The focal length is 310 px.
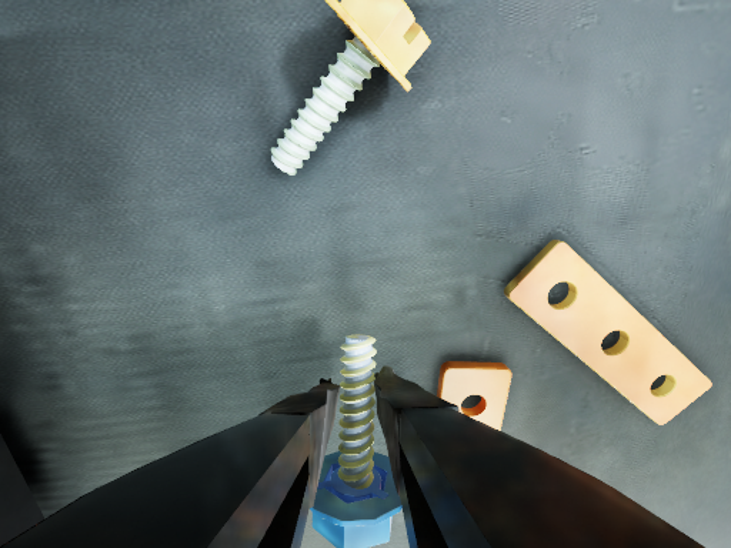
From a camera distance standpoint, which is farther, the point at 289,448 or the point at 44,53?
the point at 44,53

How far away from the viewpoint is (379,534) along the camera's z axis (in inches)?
3.53

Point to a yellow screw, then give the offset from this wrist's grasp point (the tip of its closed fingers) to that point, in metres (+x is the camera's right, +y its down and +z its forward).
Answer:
[393,40], offset (0.010, -0.097, -0.023)

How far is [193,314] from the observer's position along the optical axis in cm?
13.0

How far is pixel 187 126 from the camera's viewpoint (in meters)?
0.110

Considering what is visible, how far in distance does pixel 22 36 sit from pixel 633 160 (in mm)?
217

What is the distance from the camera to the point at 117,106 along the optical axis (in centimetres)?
10.8

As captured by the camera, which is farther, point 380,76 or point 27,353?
point 27,353

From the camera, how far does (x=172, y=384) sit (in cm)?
13.9

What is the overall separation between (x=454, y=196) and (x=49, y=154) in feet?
0.484

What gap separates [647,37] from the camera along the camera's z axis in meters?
0.109

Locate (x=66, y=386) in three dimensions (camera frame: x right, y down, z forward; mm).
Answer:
(-131, 49, 137)

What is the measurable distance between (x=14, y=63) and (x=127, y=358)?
0.111 m

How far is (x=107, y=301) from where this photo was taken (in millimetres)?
127

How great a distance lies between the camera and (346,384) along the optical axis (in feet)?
0.314

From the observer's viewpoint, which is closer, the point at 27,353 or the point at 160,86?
the point at 160,86

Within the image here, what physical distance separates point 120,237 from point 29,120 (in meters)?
0.046

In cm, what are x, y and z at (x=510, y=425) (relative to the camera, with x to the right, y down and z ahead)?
(7.1, 7.5, 15.4)
